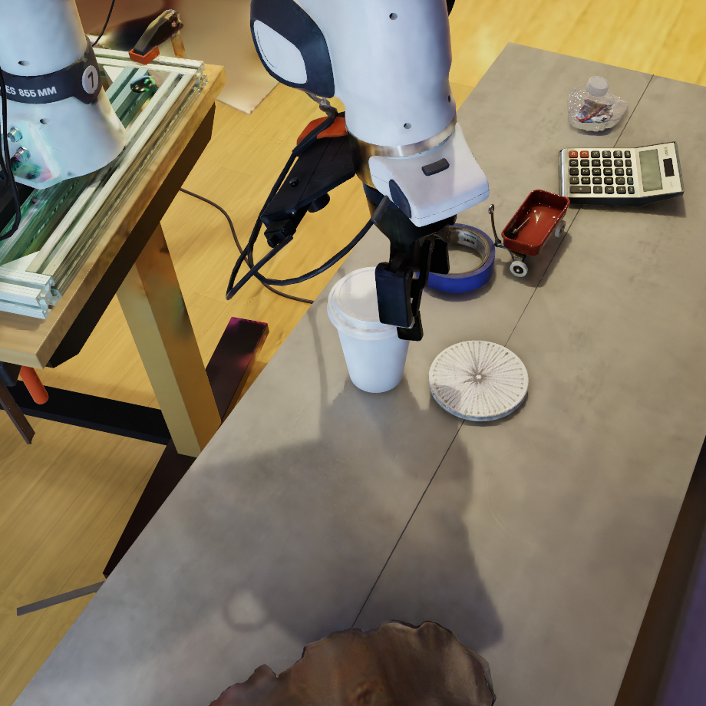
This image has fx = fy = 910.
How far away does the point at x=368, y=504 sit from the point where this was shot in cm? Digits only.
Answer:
86.6
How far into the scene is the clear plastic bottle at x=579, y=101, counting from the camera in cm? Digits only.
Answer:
121.0
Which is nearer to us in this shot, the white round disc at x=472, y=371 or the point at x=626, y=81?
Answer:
white round disc at x=472, y=371
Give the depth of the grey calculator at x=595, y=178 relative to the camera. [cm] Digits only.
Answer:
113.8
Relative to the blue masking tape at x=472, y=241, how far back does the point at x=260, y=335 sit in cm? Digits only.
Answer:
79.4
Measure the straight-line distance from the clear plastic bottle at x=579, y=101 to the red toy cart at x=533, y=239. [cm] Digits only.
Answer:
27.0
